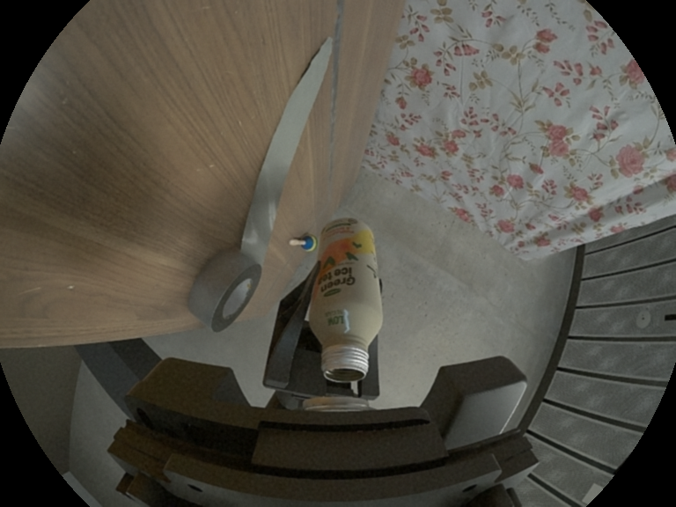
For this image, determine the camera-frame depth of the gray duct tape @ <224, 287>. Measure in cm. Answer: That's 30.5 cm.
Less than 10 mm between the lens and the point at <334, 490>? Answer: nope
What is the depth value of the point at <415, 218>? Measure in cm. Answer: It's 111.0 cm away.
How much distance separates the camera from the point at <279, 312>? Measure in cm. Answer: 25.9 cm or so.
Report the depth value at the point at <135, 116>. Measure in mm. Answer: The camera is 106 mm from the point at <135, 116>.
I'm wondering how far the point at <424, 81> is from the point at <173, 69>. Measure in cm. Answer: That's roughly 60.0 cm.
